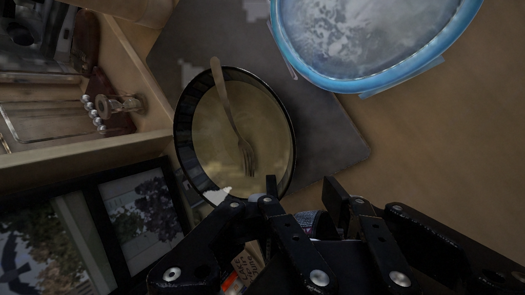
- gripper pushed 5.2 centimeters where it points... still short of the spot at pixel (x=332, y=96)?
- Yes.
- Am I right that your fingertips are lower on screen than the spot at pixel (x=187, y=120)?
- Yes.
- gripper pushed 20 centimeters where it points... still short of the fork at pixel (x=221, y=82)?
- No.
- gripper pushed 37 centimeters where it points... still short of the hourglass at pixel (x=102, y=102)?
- No.
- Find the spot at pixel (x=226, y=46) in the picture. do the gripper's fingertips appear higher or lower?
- Lower.
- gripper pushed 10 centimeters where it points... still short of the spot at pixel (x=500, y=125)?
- No.
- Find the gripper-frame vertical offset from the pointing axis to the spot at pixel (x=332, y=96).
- Up 6.5 centimeters.
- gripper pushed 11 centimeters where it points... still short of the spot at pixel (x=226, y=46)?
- Yes.
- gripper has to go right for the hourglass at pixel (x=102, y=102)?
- No.
